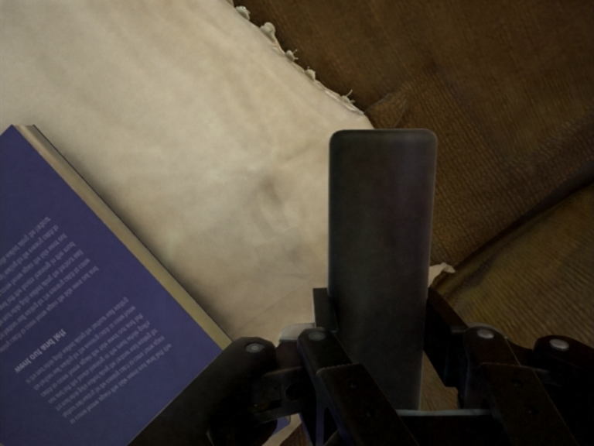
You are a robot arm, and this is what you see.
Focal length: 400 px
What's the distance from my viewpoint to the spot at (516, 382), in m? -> 0.092m
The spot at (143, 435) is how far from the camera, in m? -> 0.081m
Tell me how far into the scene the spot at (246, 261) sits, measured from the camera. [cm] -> 25.1cm
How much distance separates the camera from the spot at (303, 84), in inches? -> 11.8in
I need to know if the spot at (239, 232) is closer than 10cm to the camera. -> No
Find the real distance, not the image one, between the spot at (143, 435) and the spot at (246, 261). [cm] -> 17.1cm
